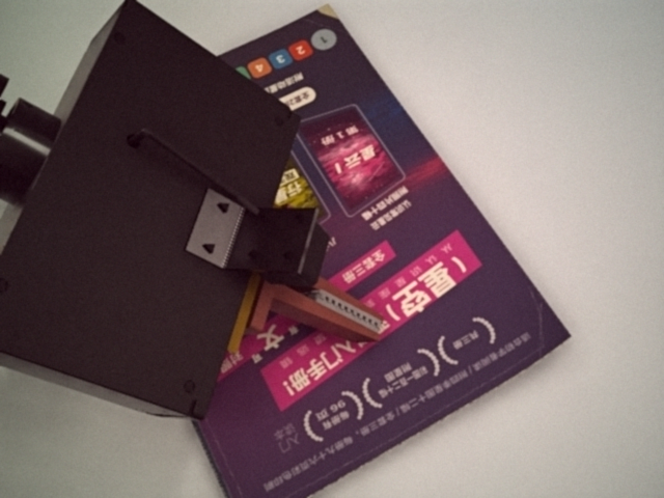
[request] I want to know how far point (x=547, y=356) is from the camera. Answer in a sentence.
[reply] In camera coordinates, point (x=547, y=356) has a depth of 33.2 cm.
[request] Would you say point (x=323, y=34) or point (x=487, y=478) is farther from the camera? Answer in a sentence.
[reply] Of point (x=323, y=34) and point (x=487, y=478), the more remote from the camera is point (x=323, y=34).
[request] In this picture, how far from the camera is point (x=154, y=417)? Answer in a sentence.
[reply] The photo places point (x=154, y=417) at a depth of 32.2 cm.
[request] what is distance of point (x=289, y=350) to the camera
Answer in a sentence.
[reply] The depth of point (x=289, y=350) is 32.7 cm.
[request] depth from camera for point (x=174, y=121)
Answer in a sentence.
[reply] Point (x=174, y=121) appears at a camera distance of 25.1 cm.
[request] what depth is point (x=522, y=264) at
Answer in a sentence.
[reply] Point (x=522, y=264) sits 35.3 cm from the camera.
